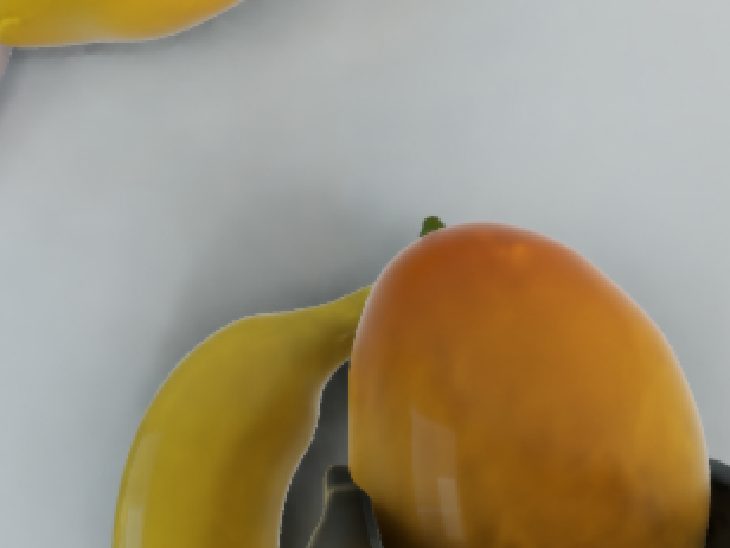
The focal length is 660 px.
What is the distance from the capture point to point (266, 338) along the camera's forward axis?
144mm

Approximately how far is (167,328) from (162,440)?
5.3cm

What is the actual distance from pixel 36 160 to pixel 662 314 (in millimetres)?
205

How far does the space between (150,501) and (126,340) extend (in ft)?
0.216

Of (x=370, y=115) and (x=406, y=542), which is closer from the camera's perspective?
(x=406, y=542)

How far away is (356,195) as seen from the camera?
7.23 inches

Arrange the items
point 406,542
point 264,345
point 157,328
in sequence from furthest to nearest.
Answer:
point 157,328 → point 264,345 → point 406,542

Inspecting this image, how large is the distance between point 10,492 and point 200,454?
0.291 feet

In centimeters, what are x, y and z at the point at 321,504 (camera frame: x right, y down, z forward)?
(-1.0, 5.8, 15.7)

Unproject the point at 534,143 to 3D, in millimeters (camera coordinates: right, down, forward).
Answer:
(48, -37, 180)

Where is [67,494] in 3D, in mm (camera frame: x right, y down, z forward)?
(-86, 63, 169)

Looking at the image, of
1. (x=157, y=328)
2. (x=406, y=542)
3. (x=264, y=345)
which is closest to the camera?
(x=406, y=542)

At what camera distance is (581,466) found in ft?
0.273

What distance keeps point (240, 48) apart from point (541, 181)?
4.18 inches

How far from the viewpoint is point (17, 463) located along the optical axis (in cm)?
17.4

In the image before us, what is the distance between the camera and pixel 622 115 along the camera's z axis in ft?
0.587

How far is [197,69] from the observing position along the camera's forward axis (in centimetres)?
20.9

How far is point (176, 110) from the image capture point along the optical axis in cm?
20.5

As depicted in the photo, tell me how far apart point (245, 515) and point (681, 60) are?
17.9cm

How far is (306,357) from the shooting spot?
14.6 cm

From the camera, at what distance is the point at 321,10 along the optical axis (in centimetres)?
20.8

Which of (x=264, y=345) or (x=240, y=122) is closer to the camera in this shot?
(x=264, y=345)
